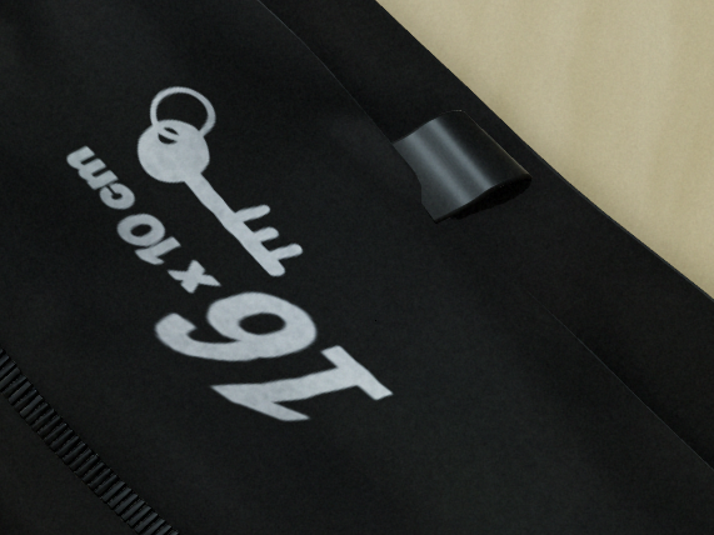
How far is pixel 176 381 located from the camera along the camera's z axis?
10.59 inches

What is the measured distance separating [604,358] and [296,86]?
0.209 ft

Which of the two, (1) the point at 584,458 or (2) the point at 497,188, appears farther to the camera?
(2) the point at 497,188

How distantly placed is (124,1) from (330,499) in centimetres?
8.8

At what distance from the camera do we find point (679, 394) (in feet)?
0.937

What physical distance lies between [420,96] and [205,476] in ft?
0.265

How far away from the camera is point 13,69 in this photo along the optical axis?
0.963ft

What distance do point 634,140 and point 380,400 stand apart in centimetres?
6.8

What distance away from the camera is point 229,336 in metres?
0.279

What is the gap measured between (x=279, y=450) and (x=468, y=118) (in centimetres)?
6.8

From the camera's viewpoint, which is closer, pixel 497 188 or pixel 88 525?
pixel 88 525

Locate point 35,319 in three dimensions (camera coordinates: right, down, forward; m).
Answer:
(-0.045, 0.007, 0.267)

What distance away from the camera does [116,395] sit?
263mm

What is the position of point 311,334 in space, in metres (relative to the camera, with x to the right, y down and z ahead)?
(-0.007, 0.010, 0.284)

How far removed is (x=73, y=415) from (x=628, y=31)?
0.123 m

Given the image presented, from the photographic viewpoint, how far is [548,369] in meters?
0.284

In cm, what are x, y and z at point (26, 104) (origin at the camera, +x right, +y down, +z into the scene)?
(-5.0, -2.5, 29.2)

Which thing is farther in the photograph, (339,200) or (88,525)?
(339,200)

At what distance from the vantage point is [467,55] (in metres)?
0.323

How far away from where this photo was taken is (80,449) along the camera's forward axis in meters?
0.259

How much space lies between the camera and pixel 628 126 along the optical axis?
1.039 ft
